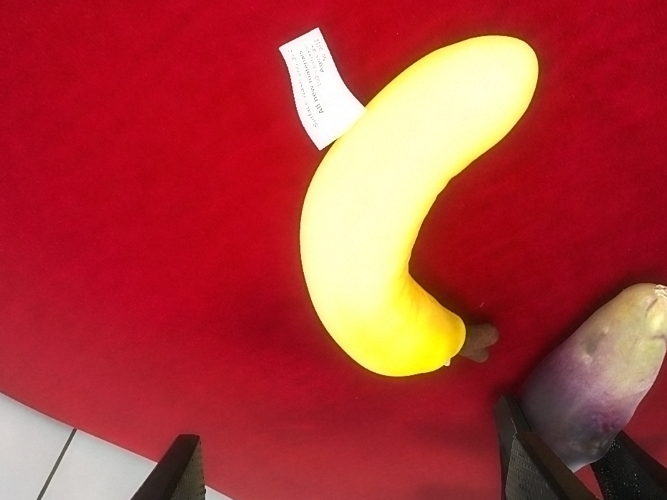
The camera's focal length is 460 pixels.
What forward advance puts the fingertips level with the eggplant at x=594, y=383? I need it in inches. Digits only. 4
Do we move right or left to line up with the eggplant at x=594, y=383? right
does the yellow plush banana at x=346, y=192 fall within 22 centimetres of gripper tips yes
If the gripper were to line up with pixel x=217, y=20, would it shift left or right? left
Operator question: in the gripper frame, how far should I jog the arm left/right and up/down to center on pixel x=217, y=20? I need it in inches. 2 left, then 5 up
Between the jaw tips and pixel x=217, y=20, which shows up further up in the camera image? pixel x=217, y=20
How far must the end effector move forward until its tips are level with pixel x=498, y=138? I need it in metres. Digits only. 0.06
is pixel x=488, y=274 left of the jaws no
